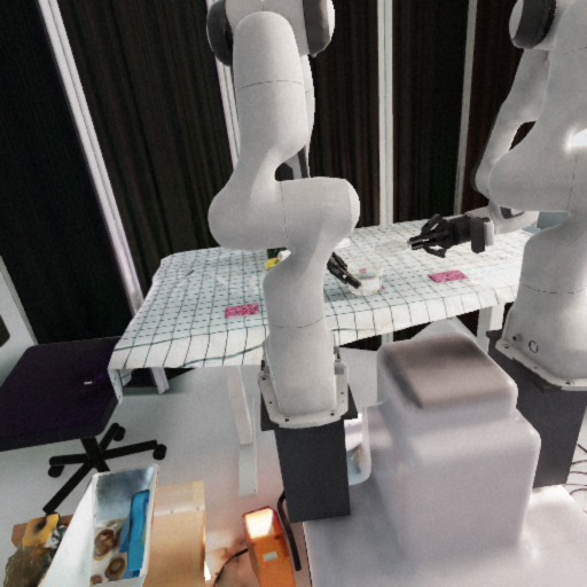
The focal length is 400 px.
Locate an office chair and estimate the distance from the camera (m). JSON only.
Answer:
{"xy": [78, 396], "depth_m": 1.266}

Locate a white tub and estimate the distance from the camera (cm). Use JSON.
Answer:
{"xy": [95, 510], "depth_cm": 122.5}

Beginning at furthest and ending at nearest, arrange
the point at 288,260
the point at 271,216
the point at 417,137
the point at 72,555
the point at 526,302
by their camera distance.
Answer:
1. the point at 417,137
2. the point at 72,555
3. the point at 526,302
4. the point at 288,260
5. the point at 271,216

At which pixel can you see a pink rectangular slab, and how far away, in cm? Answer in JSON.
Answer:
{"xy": [243, 311], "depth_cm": 110.9}

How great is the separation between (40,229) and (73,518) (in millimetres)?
1198

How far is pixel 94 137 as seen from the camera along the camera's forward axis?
1544mm

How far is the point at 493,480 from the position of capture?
708 millimetres

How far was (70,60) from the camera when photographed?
1.432m

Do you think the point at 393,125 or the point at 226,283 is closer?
the point at 226,283

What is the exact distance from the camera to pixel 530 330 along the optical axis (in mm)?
768

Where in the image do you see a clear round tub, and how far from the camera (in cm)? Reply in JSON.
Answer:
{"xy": [369, 280], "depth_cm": 109.8}

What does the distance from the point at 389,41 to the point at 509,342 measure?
1207 mm

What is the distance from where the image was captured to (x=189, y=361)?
1021 mm

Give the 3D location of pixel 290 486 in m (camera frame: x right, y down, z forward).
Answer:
(-0.006, 0.414, 0.864)

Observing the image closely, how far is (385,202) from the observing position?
5.669ft

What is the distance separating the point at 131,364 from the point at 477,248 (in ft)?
3.091

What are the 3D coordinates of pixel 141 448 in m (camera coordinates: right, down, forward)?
(-0.592, 0.605, 1.570)

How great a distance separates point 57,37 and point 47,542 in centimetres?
162.5

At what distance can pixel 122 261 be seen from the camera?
1725 mm

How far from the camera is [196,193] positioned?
1814 mm

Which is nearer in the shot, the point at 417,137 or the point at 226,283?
the point at 226,283
